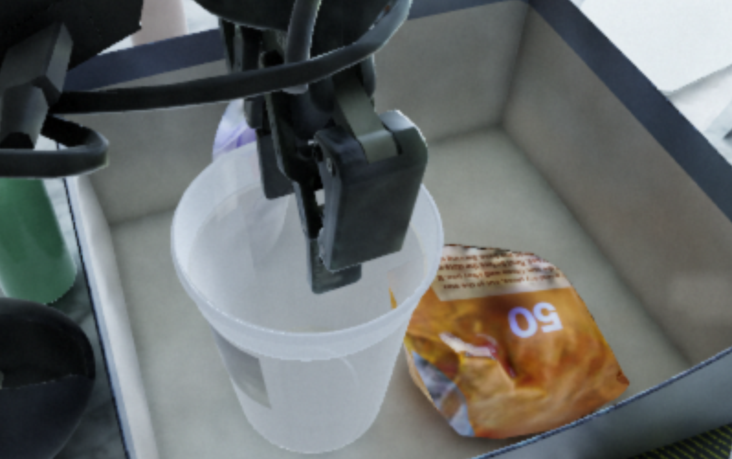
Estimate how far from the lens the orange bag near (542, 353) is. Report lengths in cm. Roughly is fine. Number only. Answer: 38
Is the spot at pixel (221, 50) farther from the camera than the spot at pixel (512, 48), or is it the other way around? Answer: spot at pixel (512, 48)
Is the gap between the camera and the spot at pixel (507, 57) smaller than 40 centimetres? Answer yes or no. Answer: no
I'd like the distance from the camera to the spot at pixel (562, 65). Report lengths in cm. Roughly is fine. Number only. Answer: 50
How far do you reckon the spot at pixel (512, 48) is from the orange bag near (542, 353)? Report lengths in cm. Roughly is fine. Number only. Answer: 24
